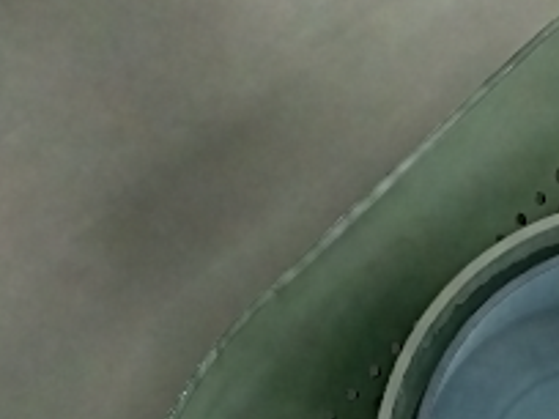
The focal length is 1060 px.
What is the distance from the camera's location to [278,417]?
28.3 cm

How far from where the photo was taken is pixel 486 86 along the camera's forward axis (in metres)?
0.241

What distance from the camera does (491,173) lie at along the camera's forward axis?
0.293 m

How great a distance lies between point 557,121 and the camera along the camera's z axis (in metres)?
0.301

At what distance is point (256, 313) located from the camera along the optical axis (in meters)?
0.227

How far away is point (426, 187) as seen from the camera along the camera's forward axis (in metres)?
0.261

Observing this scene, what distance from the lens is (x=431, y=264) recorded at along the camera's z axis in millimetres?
297
